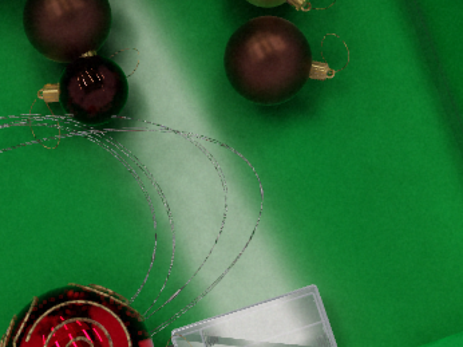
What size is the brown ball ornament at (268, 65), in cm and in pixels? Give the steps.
True size ~ 3.9 cm
Endpoints: (237, 93), (305, 35)
Size in pixels = sqrt((305 - 237)**2 + (93 - 35)**2) = 89 px
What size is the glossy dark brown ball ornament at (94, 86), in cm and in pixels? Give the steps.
True size ~ 3.1 cm
Endpoints: (67, 113), (117, 64)
Size in pixels = sqrt((117 - 67)**2 + (113 - 64)**2) = 70 px
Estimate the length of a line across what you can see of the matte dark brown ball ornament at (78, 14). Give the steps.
True size ~ 3.9 cm
Endpoints: (24, 30), (109, 5)
Size in pixels = sqrt((109 - 24)**2 + (30 - 5)**2) = 89 px
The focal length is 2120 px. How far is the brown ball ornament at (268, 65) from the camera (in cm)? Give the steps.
Distance = focal length * true size / size in pixels = 2120 * 3.9 / 89 = 92.9 cm
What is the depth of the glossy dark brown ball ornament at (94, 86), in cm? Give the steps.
Distance = focal length * true size / size in pixels = 2120 * 3.1 / 70 = 93.9 cm
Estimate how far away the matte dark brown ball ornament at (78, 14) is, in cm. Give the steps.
Distance = focal length * true size / size in pixels = 2120 * 3.9 / 89 = 92.9 cm
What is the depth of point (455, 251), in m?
0.940
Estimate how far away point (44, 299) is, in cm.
87.3
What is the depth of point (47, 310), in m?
0.865
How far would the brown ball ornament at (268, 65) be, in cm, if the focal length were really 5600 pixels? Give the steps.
Distance = focal length * true size / size in pixels = 5600 * 3.9 / 89 = 245.4 cm
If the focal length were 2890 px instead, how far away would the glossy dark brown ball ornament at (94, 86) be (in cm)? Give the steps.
Distance = focal length * true size / size in pixels = 2890 * 3.1 / 70 = 128.0 cm
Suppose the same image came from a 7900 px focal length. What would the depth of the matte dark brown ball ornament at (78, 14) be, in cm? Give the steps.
Distance = focal length * true size / size in pixels = 7900 * 3.9 / 89 = 346.2 cm
